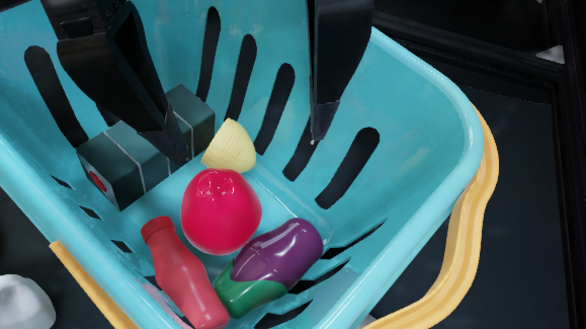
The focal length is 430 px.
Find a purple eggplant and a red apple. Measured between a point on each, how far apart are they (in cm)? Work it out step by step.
Purple eggplant: pixel (237, 293), depth ~ 24.5 cm
Red apple: pixel (214, 192), depth ~ 24.7 cm
Difference across the image ~ 5.9 cm
Depth difference = 24.7 - 24.5 = 0.2 cm
Total distance = sqrt(difference across the image**2 + depth difference**2) = sqrt(5.9**2 + 0.2**2) = 5.9 cm
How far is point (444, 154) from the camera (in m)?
0.20
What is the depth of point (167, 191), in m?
0.30
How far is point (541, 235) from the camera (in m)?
0.33
